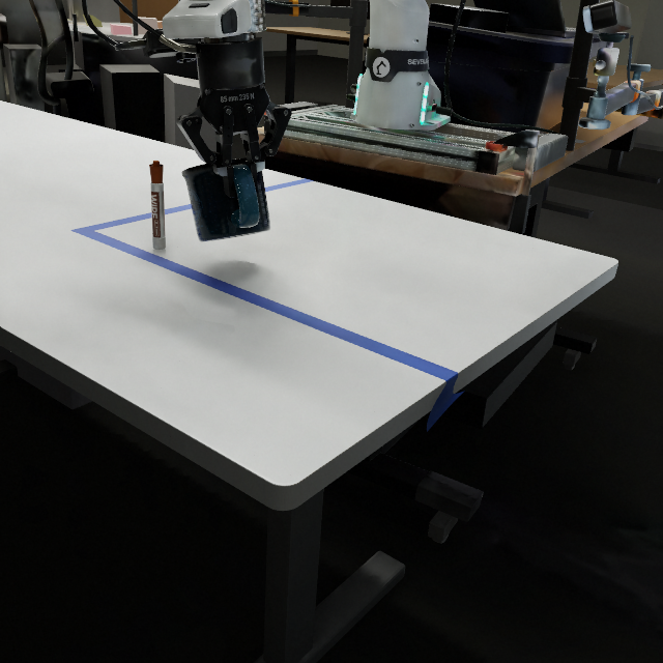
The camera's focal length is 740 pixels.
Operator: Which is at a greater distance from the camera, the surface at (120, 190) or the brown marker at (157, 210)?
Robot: The surface at (120, 190).
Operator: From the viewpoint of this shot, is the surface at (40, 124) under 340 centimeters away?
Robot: Yep.
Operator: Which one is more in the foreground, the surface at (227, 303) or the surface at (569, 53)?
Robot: The surface at (227, 303).
